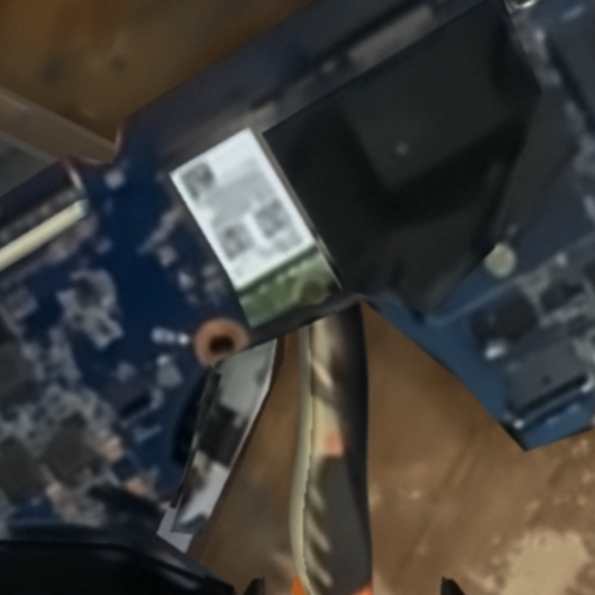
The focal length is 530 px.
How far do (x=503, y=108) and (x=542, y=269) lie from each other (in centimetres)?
2.5

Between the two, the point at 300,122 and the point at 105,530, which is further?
the point at 105,530

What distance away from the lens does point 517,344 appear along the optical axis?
0.082m

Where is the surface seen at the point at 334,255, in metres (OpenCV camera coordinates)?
(0.006, -0.006, 0.079)

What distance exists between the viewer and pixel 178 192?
0.081 meters

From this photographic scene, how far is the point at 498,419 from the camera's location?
0.085 meters

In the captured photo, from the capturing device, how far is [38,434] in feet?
0.304

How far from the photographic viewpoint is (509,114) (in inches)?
2.82

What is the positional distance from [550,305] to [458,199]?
2.2 cm

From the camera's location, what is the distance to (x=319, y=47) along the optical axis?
0.243 ft

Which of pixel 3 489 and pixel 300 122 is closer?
pixel 300 122

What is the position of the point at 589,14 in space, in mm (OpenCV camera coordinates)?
(43, -41, 69)

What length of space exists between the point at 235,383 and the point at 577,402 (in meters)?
0.055

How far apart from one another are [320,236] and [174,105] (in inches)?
1.17

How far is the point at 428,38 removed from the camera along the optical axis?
0.230 ft

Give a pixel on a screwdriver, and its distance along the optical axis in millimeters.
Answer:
(314, 511), 96 millimeters

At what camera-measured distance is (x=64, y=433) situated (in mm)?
92
